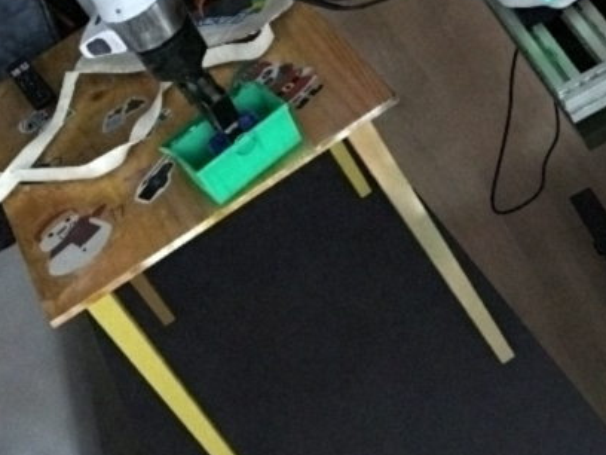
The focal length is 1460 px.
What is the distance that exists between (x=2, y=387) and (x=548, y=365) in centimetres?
100.7

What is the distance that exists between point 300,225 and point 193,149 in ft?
2.456

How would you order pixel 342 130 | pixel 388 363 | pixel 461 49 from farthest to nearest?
pixel 461 49, pixel 388 363, pixel 342 130

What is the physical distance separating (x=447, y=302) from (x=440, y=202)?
0.845 m

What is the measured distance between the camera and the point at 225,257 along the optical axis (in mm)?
2535

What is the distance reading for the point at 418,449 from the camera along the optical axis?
2.050 m

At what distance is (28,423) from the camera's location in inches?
96.46

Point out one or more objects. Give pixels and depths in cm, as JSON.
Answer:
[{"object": "remote control", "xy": [28, 78], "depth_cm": 213.4}, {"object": "green box", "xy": [263, 136], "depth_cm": 172.8}]

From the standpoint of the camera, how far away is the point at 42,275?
1.803 metres

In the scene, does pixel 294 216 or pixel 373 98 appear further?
pixel 294 216

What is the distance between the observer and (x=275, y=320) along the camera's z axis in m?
2.366

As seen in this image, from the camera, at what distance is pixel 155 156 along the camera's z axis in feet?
6.155

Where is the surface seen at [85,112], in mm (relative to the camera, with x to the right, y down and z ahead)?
(-304, -161, 2030)

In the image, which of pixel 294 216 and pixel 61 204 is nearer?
pixel 61 204

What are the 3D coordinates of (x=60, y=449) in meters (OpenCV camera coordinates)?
(-0.397, 0.363, 2.377)

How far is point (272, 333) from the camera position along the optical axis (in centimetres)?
234.7

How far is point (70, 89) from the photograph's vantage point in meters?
2.053

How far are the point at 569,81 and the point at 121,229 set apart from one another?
612 millimetres
